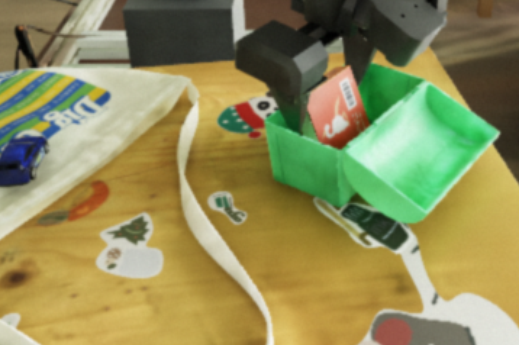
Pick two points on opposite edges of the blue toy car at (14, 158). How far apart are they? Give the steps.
Real span ≈ 3.2 cm
Edge pixels: (1, 152), (37, 169)
Apparent span = √((37 − 1)² + (169 − 152)²) = 40 px
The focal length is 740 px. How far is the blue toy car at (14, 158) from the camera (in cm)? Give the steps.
Depth = focal length × real span ÷ apparent span = 740 × 3.2 ÷ 40 = 59.2 cm
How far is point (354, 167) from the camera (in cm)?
56.5
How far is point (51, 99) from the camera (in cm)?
74.4
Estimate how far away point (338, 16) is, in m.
0.56
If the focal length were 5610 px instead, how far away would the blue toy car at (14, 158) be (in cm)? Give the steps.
Depth = focal length × real span ÷ apparent span = 5610 × 3.2 ÷ 40 = 448.8 cm
